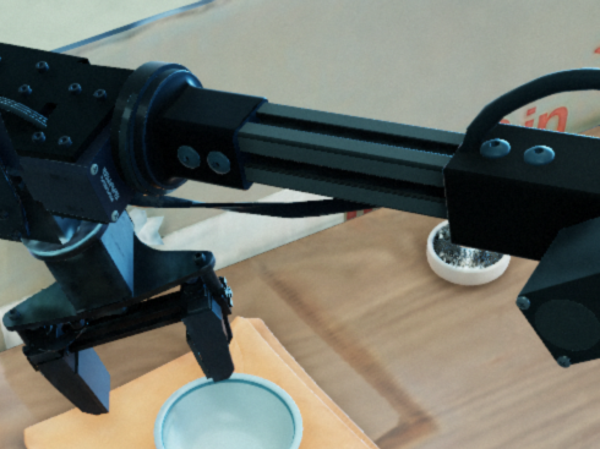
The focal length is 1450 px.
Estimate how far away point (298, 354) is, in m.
0.77
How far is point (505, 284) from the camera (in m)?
0.79
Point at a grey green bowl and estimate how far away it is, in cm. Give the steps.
Position in the image: (192, 432)
Endpoints: (154, 435), (302, 435)
Size in pixels = 302 - 154 = 148 px
Actual size ≈ 7.1 cm
Distance = focal length · actual size / size in pixels = 1450 · 7.1 / 148 = 69.6 cm
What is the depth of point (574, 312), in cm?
39.7
